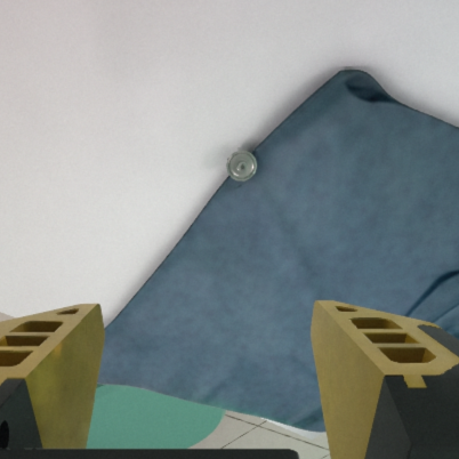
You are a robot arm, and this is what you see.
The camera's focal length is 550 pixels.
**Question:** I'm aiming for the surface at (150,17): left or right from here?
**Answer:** left

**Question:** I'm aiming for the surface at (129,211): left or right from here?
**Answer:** left

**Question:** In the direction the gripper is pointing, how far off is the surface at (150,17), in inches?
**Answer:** 6.7 inches

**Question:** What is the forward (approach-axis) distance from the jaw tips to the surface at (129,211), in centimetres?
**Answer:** 19.7 centimetres

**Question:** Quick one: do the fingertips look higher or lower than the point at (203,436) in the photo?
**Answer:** higher

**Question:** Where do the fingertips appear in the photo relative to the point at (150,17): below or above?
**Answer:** below

